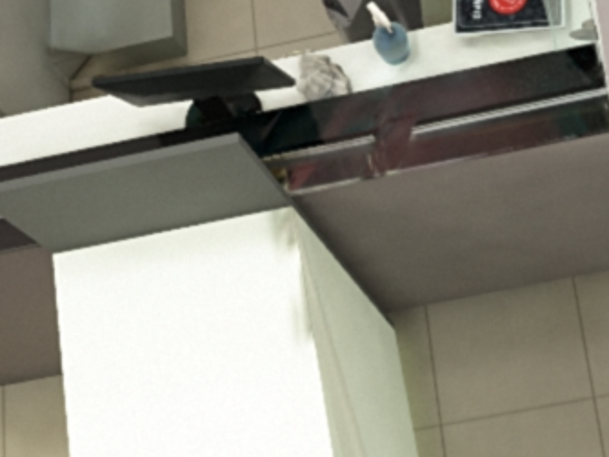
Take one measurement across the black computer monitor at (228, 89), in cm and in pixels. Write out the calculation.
Physical size ≈ 45.1 cm
Opposite edges: (131, 103), (295, 81)
Apparent size = √((295 − 131)² + (103 − 81)²) = 165 px
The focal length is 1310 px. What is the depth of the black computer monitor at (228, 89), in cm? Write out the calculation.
Distance from the camera = focal length × physical size / apparent size = 1310 × 45.1 / 165 = 358.1 cm
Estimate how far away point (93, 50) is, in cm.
498.3
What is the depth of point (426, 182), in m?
3.641
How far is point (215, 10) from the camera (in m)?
5.144
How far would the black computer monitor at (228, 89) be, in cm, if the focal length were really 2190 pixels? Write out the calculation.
Distance from the camera = focal length × physical size / apparent size = 2190 × 45.1 / 165 = 598.6 cm
